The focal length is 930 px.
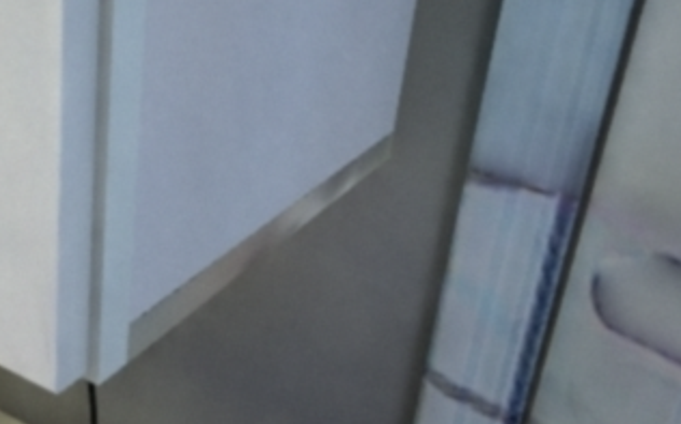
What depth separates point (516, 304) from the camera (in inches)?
23.98

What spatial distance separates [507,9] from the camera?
0.55m

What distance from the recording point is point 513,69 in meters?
0.56

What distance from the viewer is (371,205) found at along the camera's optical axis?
2.111 ft

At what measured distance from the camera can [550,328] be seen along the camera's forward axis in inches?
24.53

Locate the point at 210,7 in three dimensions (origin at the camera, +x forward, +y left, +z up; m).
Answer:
(0.356, 0.050, 0.079)

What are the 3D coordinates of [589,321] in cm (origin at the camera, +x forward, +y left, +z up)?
(59.8, -14.3, -6.4)

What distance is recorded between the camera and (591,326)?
1.960 ft

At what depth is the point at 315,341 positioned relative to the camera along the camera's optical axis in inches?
27.61

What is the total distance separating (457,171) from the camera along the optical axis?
61.0 centimetres

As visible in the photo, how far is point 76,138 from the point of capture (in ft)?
1.00

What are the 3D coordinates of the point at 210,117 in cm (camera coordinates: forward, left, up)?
(38.3, 5.4, 3.9)
